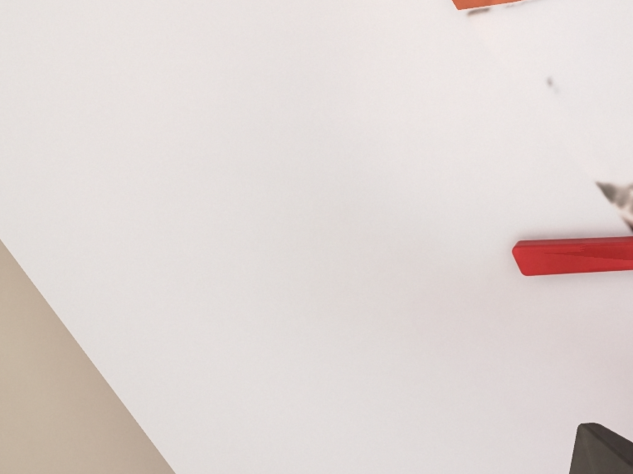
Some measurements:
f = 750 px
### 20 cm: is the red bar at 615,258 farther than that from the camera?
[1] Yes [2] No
[1]

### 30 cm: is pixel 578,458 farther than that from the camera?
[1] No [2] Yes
[1]

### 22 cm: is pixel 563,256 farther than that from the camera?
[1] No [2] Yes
[2]

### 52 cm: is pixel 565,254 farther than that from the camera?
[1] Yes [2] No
[2]

